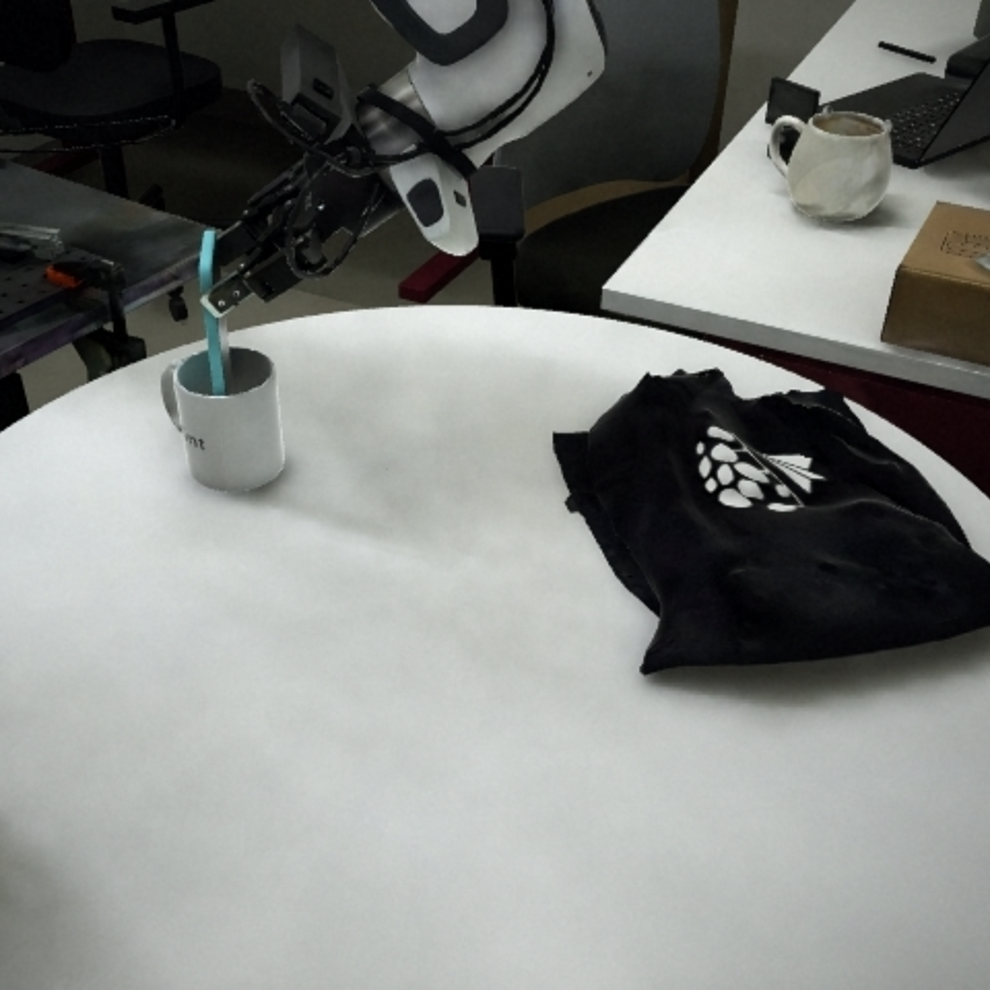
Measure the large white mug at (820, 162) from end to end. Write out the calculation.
True size: about 14.5 cm
Opposite edges: (773, 162), (893, 162)
Apparent size = 893 - 773 = 120 px
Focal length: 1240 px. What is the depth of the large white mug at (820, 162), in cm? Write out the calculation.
Distance from the camera = focal length * true size / apparent size = 1240 * 14.5 / 120 = 149.8 cm
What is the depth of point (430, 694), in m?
0.844
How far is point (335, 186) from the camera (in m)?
0.886
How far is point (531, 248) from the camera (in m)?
1.935
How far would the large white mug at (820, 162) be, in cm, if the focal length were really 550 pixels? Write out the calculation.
Distance from the camera = focal length * true size / apparent size = 550 * 14.5 / 120 = 66.5 cm
